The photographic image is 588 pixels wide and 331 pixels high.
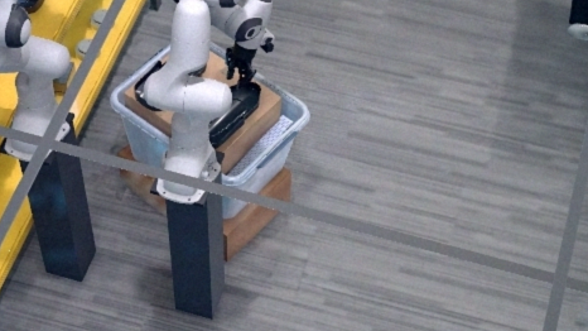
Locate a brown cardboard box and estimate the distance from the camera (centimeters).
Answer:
(255,132), 453.3 centimeters

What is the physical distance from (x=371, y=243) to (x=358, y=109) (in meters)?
0.630

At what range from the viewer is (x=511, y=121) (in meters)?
5.253

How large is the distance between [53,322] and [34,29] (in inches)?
41.01

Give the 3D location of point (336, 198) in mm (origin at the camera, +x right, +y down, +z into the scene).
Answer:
(161, 127, 5014)

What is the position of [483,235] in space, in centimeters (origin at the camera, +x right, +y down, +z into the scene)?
(71.0, 26.2, 493.7)

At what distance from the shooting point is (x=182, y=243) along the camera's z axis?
14.207 feet

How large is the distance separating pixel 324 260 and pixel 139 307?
0.700 meters

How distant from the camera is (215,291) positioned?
15.110 ft

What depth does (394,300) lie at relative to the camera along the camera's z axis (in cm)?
476.6

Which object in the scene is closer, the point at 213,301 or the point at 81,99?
the point at 213,301

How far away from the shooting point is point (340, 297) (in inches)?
187.62

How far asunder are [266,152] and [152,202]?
66.6cm

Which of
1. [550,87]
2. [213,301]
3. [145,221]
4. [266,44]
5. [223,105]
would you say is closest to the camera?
[223,105]

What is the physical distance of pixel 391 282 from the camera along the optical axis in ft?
15.776

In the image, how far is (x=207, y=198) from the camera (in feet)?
13.386

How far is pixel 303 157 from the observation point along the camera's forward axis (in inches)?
201.71

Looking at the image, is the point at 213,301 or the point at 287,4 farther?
the point at 287,4
